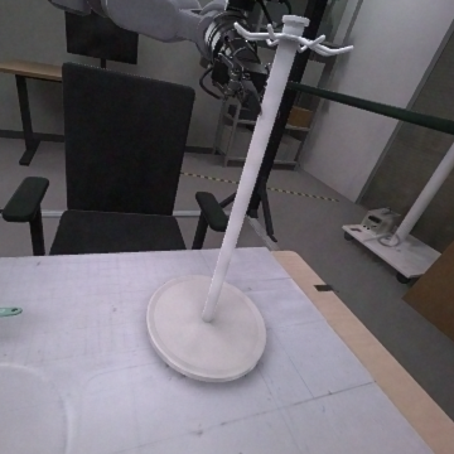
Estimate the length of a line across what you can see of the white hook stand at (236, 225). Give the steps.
Physical size ≈ 44.7 cm
Edge pixels: (191, 378), (298, 16)
Size in the image = sqrt((298 - 191)^2 + (378 - 16)^2) = 377 px
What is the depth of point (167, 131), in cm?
104.8
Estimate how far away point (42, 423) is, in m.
0.332
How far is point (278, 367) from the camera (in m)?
0.448
